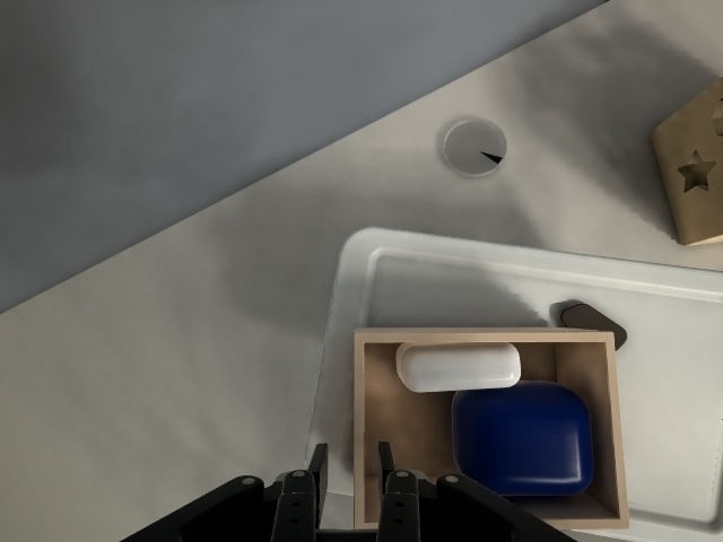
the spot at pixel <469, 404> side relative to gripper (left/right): Right.
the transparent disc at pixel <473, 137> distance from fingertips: 386 millimetres.
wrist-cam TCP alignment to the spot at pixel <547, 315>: 156 millimetres to the right, then 75 millimetres up.
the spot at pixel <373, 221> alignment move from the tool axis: 19 millimetres to the right, then 187 millimetres up.
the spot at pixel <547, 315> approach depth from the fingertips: 96 millimetres.
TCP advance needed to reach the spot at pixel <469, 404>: 46 millimetres.
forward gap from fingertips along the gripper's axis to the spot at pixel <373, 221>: 220 millimetres.
